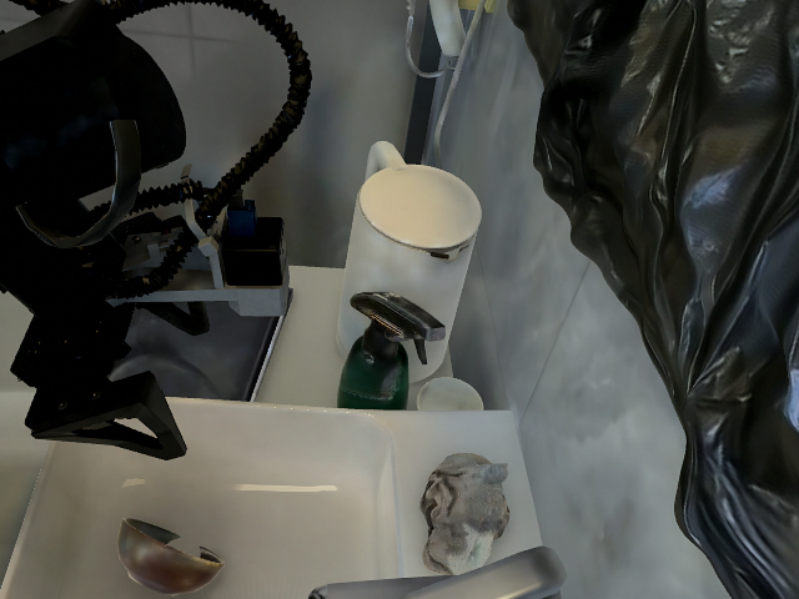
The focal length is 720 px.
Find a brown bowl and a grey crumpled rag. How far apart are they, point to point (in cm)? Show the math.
Brown bowl: pixel (151, 563), depth ≈ 57.1 cm
Grey crumpled rag: pixel (463, 528), depth ≈ 58.3 cm
Difference across the image ≈ 25.1 cm
Depth difference = 58.3 - 57.1 = 1.2 cm
Total distance = √(difference across the image² + depth difference²) = √(25.1² + 1.2²) = 25.1 cm
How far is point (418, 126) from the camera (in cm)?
130.5
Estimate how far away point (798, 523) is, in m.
0.280
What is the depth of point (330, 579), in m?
0.653
